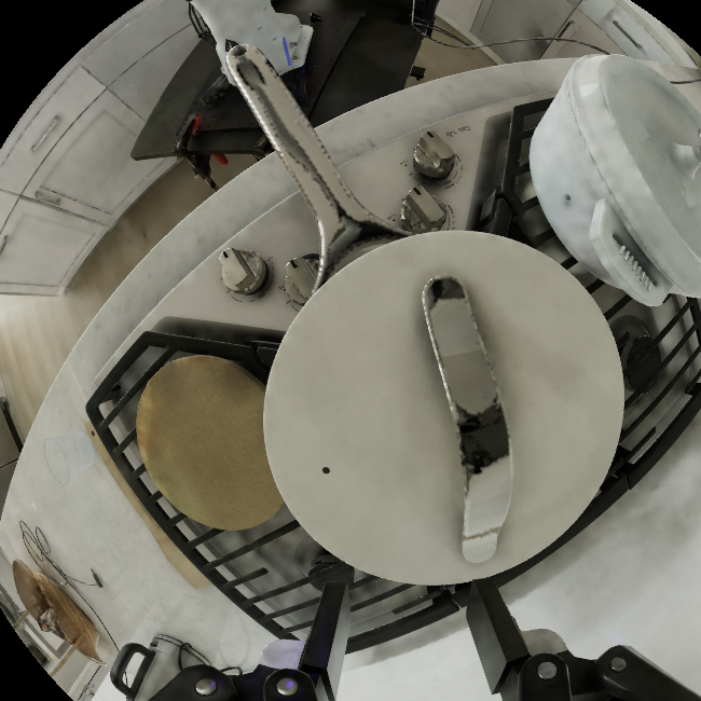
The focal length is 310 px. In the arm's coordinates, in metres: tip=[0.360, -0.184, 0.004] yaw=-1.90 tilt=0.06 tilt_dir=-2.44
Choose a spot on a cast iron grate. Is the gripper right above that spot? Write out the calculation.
Cast iron grate: pixel (182, 345)
Going straight down, the gripper lands at: (397, 508)
Gap right in the image ≈ -0.190 m
Gap up in the image ≈ 0.083 m
Image right, in the arm's axes = (cos(yaw), sin(yaw)) = (cos(-1.90), sin(-1.90)) = (-0.323, -0.946)
Image up, in the arm's axes = (-sin(yaw), cos(yaw)) = (0.946, -0.323)
Move = gap right × image right + gap up × image up = -0.190 × (-0.323, -0.946) + 0.083 × (0.946, -0.323) = (0.140, 0.153) m
New position = tip + move = (0.360, -0.184) + (0.140, 0.153) = (0.500, -0.031) m
Length of the move = √(0.140² + 0.153²) = 0.207 m
Lined up (within 0.02 m)? 0.207 ≥ 0.02, so no
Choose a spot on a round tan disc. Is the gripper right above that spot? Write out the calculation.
Round tan disc: pixel (192, 394)
Going straight down, the gripper lands at: (397, 508)
Gap right in the image ≈ -0.174 m
Gap up in the image ≈ 0.040 m
Image right, in the arm's axes = (cos(yaw), sin(yaw)) = (cos(-1.90), sin(-1.90)) = (-0.323, -0.946)
Image up, in the arm's axes = (-sin(yaw), cos(yaw)) = (0.946, -0.323)
Move = gap right × image right + gap up × image up = -0.174 × (-0.323, -0.946) + 0.040 × (0.946, -0.323) = (0.094, 0.152) m
New position = tip + move = (0.360, -0.184) + (0.094, 0.152) = (0.454, -0.032) m
Length of the move = √(0.094² + 0.152²) = 0.179 m
Lined up (within 0.02 m)? 0.179 ≥ 0.02, so no
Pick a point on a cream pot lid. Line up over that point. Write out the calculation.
Cream pot lid: pixel (394, 431)
Going straight down, the gripper lands at: (397, 508)
Gap right in the image ≈ -0.002 m
Gap up in the image ≈ 0.043 m
Image right, in the arm's axes = (cos(yaw), sin(yaw)) = (cos(-1.90), sin(-1.90)) = (-0.323, -0.946)
Image up, in the arm's axes = (-sin(yaw), cos(yaw)) = (0.946, -0.323)
Move = gap right × image right + gap up × image up = -0.002 × (-0.323, -0.946) + 0.043 × (0.946, -0.323) = (0.041, -0.012) m
New position = tip + move = (0.360, -0.184) + (0.041, -0.012) = (0.401, -0.196) m
Length of the move = √(0.041² + (-0.012)²) = 0.043 m
Lined up before the move (within 0.02 m)? 0.043 ≥ 0.02, so no
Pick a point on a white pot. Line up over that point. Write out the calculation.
White pot: pixel (581, 206)
Going straight down, the gripper lands at: (397, 508)
Gap right in the image ≈ 0.148 m
Gap up in the image ≈ 0.192 m
Image right, in the arm's axes = (cos(yaw), sin(yaw)) = (cos(-1.90), sin(-1.90)) = (-0.323, -0.946)
Image up, in the arm's axes = (-sin(yaw), cos(yaw)) = (0.946, -0.323)
Move = gap right × image right + gap up × image up = 0.148 × (-0.323, -0.946) + 0.192 × (0.946, -0.323) = (0.134, -0.202) m
New position = tip + move = (0.360, -0.184) + (0.134, -0.202) = (0.494, -0.386) m
Length of the move = √(0.134² + (-0.202)²) = 0.242 m
Lined up before the move (within 0.02 m)? 0.242 ≥ 0.02, so no
